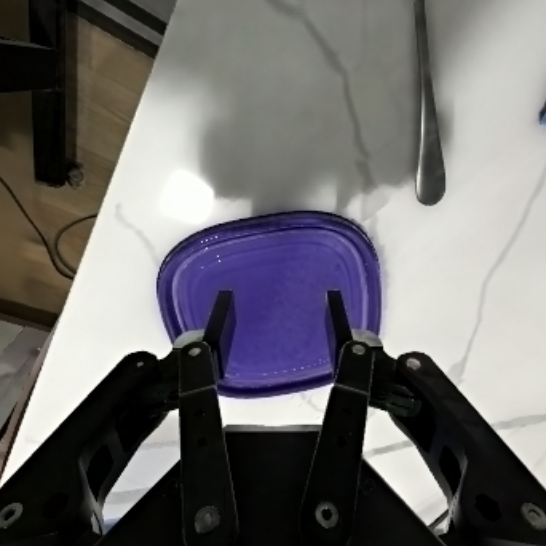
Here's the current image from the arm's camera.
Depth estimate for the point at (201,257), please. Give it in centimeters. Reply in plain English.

From the lens, the point at (201,257) is about 24.4 cm away.

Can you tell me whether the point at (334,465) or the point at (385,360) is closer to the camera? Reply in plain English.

Of the point at (334,465) and the point at (385,360), the shallower in depth is the point at (334,465).

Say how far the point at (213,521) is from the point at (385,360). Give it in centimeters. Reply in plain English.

A straight line from the point at (213,521) to the point at (385,360) would be 7.8 cm long.

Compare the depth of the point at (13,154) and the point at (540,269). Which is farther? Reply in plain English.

When the point at (13,154) and the point at (540,269) are compared by camera distance, the farther is the point at (13,154).

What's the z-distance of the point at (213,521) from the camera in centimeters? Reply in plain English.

The z-distance from the camera to the point at (213,521) is 7.8 cm.

